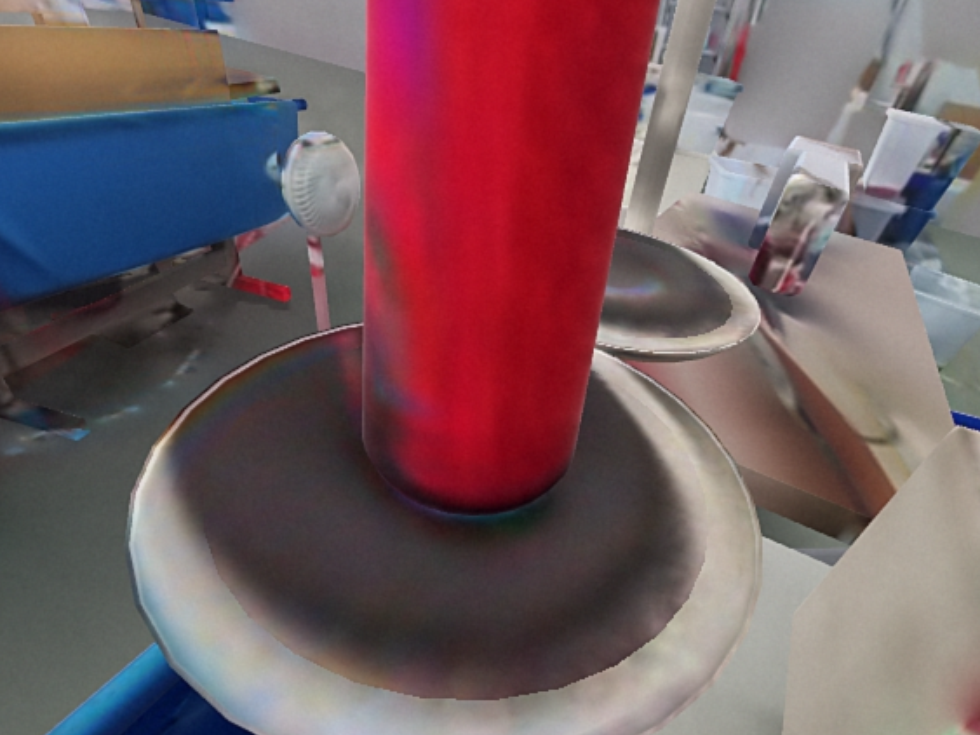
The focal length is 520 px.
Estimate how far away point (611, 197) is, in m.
0.078
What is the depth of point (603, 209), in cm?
7.7
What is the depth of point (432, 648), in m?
0.085
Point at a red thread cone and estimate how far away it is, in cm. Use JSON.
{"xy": [483, 357], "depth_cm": 8.3}
